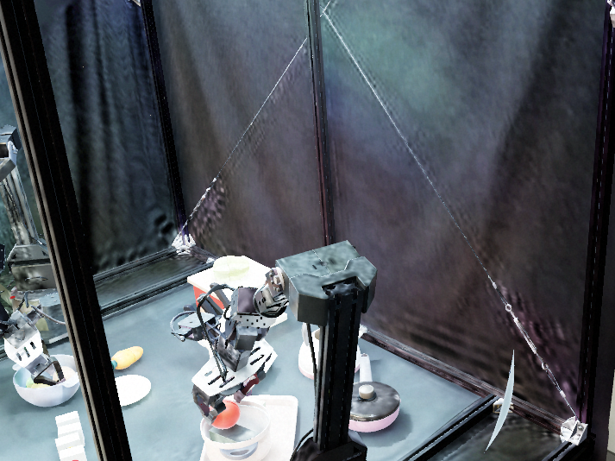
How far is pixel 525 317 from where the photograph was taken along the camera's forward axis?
1226mm

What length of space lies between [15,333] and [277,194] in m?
0.60

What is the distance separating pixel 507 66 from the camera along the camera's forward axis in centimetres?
110.8

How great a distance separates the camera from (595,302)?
1079mm

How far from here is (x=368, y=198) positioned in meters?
1.44

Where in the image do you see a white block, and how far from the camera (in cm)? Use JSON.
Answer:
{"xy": [73, 456], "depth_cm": 122.6}

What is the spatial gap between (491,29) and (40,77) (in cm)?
79.1

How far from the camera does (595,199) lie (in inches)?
40.42

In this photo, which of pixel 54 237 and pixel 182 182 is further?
pixel 182 182

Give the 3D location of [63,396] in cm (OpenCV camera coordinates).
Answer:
(-44.8, 30.6, 140.8)

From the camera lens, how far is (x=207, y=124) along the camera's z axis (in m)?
1.79

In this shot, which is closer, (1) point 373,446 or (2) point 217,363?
(2) point 217,363

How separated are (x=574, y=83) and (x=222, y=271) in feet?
2.69

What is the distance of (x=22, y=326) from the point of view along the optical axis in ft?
4.50

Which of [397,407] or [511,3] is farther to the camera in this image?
[397,407]

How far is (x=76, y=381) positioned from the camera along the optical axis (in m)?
1.40

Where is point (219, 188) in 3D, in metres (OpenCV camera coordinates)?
(-0.211, -0.100, 1.845)

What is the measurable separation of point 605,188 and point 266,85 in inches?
30.83
